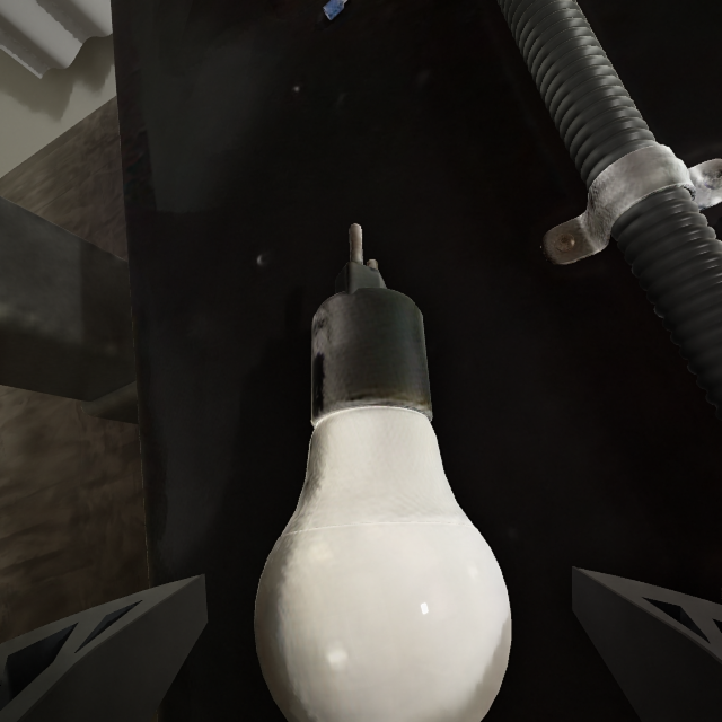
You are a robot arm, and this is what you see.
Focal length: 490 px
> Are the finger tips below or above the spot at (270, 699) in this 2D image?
above
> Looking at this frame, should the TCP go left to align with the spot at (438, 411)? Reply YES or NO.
NO
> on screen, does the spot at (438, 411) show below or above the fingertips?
above
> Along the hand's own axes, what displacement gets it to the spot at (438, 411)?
0.7 in to the right / 1.6 in up / 1.7 in forward
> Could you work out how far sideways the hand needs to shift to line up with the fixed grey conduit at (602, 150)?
2.3 in to the right
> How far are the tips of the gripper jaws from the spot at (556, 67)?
approx. 6.2 in
